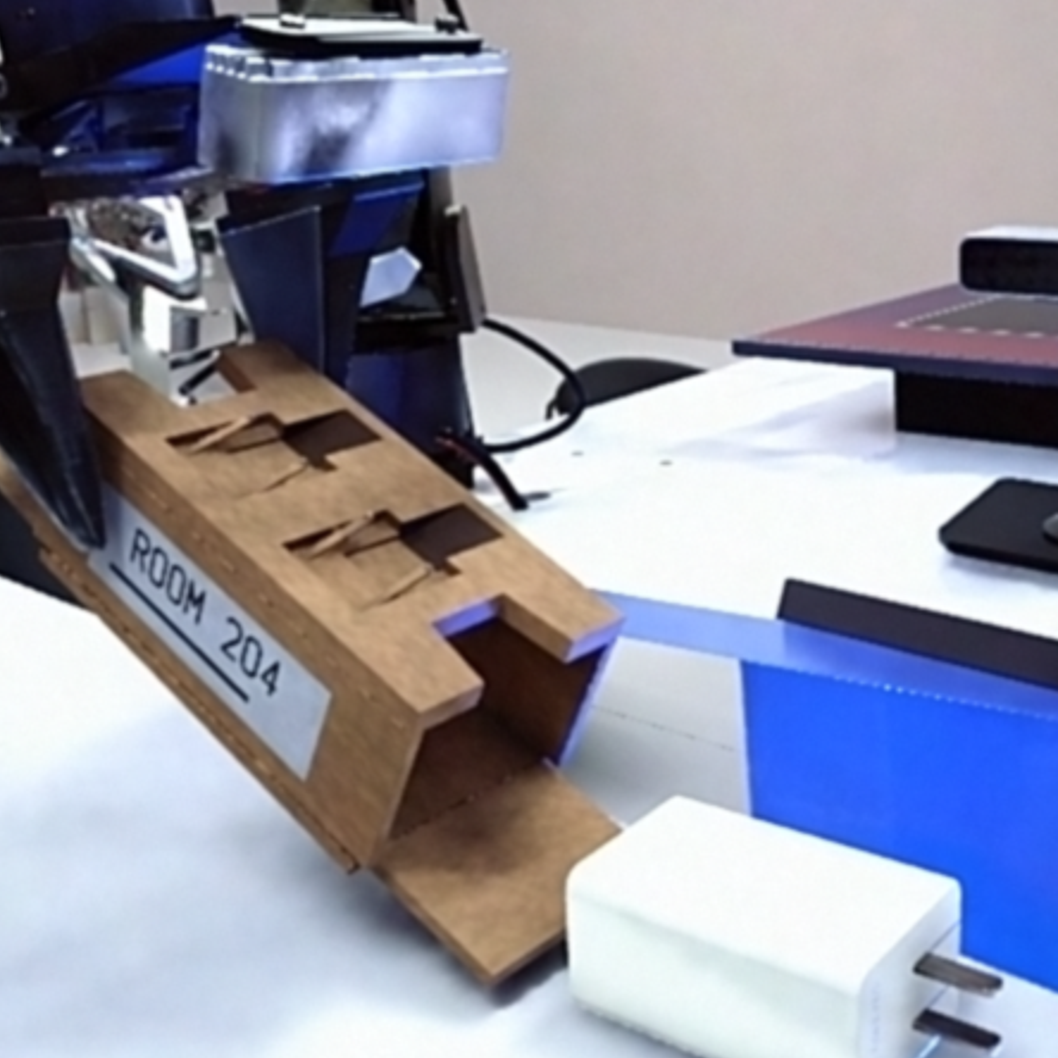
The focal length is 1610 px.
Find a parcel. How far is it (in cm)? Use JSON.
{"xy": [258, 561], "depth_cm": 34.8}
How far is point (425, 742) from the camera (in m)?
0.385
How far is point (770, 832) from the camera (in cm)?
33.8
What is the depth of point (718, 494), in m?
0.706
